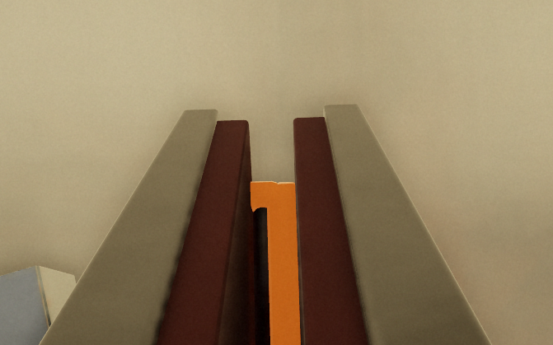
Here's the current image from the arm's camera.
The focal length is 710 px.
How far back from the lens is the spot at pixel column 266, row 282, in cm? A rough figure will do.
approximately 7 centimetres

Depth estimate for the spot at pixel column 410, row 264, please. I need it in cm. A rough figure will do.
approximately 4 centimetres

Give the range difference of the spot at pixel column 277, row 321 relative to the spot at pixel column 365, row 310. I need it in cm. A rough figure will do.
approximately 3 centimetres

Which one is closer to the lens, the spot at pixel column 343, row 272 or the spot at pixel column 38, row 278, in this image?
the spot at pixel column 343, row 272

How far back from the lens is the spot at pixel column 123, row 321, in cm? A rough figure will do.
approximately 4 centimetres

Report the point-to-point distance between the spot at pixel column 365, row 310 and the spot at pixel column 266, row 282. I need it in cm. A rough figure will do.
approximately 3 centimetres

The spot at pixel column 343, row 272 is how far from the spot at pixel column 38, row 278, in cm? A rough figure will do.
approximately 4 centimetres

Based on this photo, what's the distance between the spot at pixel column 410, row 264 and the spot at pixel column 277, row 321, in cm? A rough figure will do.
approximately 3 centimetres

